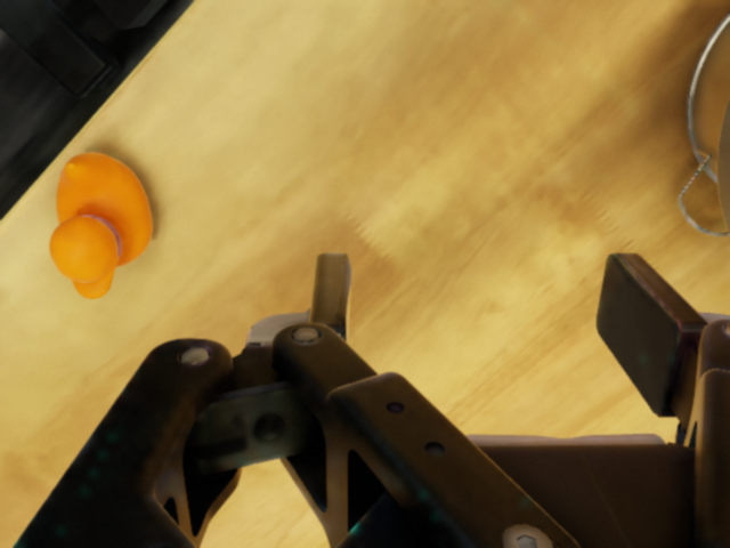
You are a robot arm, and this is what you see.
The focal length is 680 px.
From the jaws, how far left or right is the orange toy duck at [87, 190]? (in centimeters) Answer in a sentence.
Measured sideways from the fingers, the position of the orange toy duck at [87, 190] is 13.1 cm left.
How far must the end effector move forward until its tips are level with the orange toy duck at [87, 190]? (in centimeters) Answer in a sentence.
The axial distance from the jaws to the orange toy duck at [87, 190] is 9.9 cm.
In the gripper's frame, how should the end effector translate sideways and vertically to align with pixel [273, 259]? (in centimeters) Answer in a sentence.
It's 6.4 cm left and 4.8 cm down in the gripper's frame.
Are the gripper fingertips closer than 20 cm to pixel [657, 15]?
yes
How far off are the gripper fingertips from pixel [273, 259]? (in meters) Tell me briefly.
Measured from the fingertips, pixel [273, 259] is 0.147 m away.
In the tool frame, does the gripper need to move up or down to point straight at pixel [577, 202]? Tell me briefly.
Move down.
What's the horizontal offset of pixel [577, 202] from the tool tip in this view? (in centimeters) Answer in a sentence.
The horizontal offset in the image from the tool tip to pixel [577, 202] is 6.9 cm right.
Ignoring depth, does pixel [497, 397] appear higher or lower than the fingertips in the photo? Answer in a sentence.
In the photo, pixel [497, 397] appears lower than the fingertips.
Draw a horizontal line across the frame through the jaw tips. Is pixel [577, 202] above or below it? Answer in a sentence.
In the frame, pixel [577, 202] is above the jaw tips.
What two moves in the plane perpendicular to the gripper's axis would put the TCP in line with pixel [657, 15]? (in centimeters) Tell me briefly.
Shift 9.2 cm right and 5.2 cm up.
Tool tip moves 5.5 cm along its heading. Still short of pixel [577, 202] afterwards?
yes
